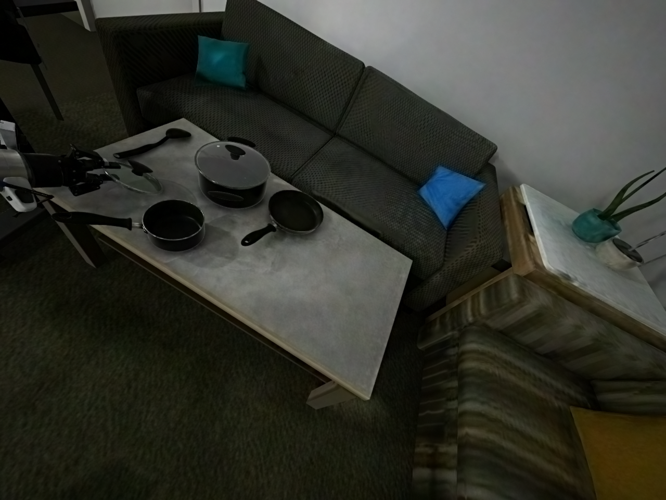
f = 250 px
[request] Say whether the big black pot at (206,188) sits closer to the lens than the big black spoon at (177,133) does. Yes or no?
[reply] yes
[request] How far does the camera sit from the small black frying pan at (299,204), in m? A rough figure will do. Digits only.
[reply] 0.99
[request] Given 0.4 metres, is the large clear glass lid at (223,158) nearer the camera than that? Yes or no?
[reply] no
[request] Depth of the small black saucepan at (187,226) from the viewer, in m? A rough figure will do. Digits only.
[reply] 0.78
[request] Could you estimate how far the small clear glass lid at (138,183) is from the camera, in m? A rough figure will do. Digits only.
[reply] 0.73
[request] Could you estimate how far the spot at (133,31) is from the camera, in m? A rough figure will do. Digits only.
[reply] 1.04
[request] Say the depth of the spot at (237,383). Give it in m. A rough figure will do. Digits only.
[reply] 0.97
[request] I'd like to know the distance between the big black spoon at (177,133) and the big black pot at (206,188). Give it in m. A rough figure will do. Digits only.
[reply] 0.33
